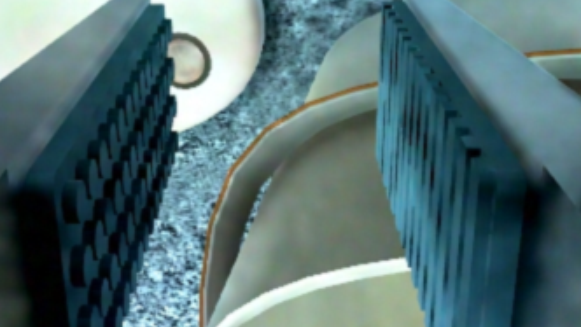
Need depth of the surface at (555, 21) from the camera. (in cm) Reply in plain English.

Its depth is about 21.7 centimetres.

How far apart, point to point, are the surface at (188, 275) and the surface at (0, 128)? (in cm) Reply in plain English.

Approximately 27.6 centimetres.

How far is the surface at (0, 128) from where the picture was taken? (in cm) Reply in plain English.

Somewhere near 6.2 centimetres.

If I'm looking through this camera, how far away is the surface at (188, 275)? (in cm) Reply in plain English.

The surface at (188, 275) sits about 33.3 centimetres away.

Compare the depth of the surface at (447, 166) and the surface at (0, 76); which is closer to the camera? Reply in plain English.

It looks like the surface at (447, 166) is nearer.

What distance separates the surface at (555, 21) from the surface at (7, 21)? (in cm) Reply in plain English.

I'd say 17.3 centimetres.

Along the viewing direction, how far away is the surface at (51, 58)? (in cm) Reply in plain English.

I'd estimate 8.0 centimetres.

